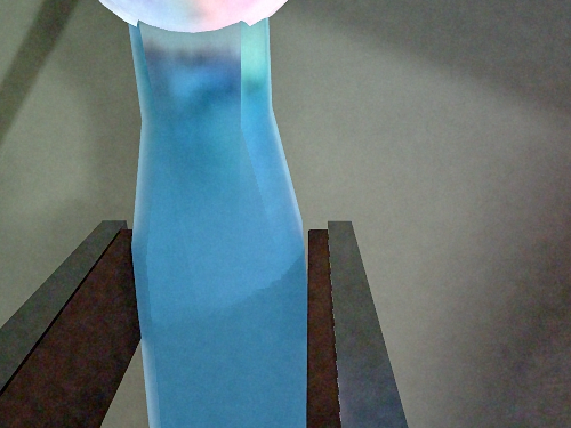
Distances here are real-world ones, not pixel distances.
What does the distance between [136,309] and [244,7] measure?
46 millimetres

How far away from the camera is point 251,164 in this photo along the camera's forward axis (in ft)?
0.201

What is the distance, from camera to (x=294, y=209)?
69 mm

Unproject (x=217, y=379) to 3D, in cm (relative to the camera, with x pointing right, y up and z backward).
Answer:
(-1.0, -2.5, -7.5)

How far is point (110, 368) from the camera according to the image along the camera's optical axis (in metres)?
0.065

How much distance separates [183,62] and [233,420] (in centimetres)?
5.5

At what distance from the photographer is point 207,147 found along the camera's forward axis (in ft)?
0.199

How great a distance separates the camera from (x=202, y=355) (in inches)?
2.90

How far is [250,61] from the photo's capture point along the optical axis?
0.188 feet

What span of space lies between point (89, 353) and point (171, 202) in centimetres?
2.0

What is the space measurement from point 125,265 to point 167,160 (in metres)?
0.018

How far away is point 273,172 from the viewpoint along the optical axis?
6.4 cm

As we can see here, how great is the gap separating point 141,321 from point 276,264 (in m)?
0.024

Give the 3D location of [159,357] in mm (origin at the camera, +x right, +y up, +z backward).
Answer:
(-19, -21, -74)

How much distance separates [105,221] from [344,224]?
3.7 cm

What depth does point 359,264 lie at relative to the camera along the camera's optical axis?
6.5 centimetres

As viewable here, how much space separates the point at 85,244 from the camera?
0.234ft

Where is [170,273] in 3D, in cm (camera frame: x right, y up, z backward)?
(-1.6, -0.8, -6.8)
